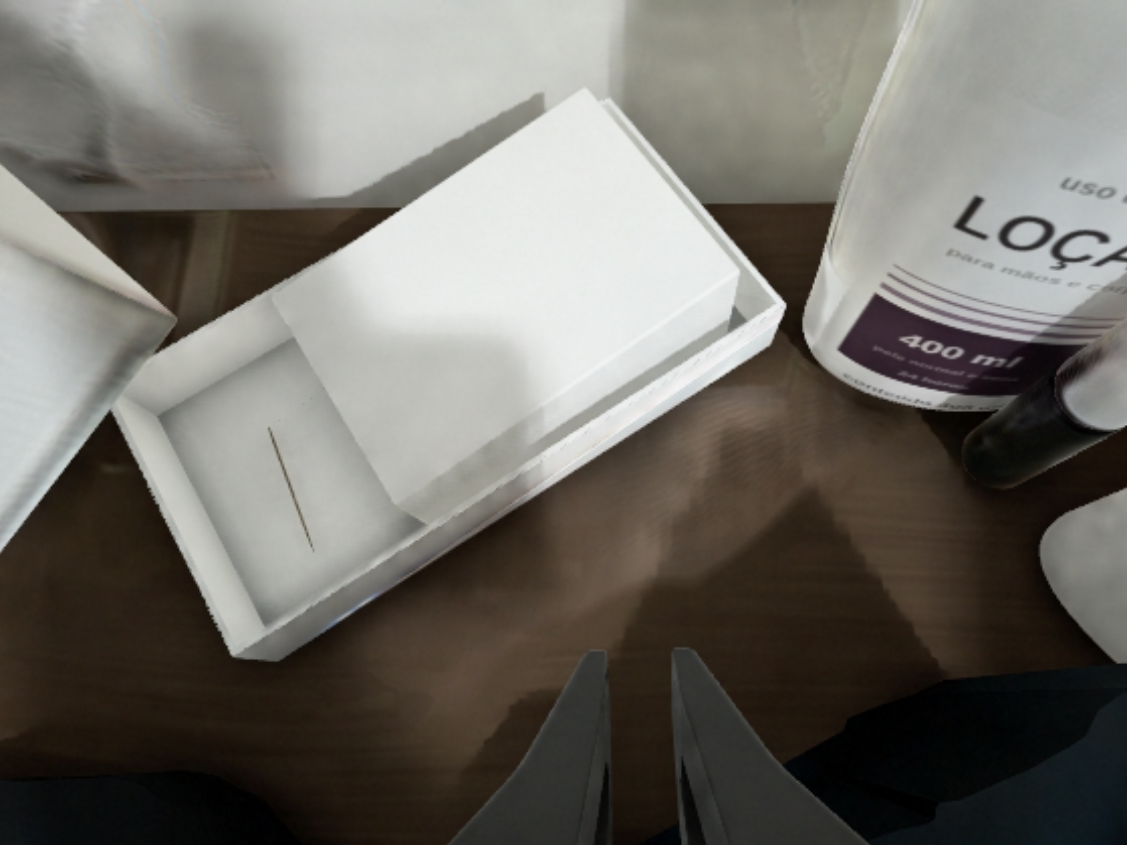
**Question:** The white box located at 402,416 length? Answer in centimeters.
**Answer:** Maybe 16.5 cm.

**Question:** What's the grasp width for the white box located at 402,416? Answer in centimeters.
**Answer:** About 8.6 cm across.

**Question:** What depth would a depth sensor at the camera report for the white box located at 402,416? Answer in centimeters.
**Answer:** About 18.2 cm from the camera.

